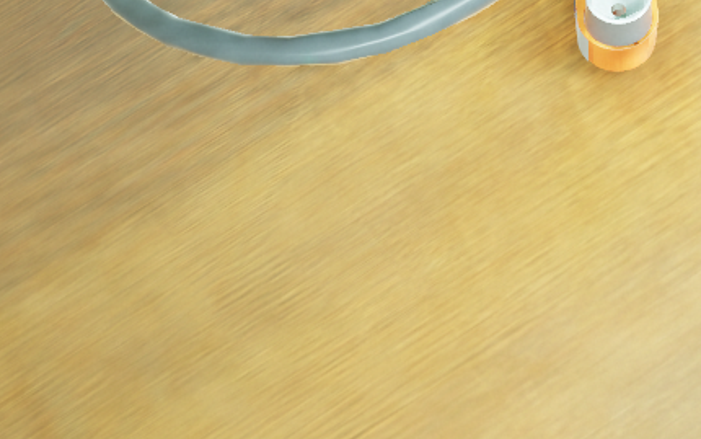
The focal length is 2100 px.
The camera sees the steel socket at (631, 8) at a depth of 51.0 centimeters.
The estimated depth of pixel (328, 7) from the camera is 53.9 centimeters.
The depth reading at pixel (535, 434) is 48.6 centimeters.
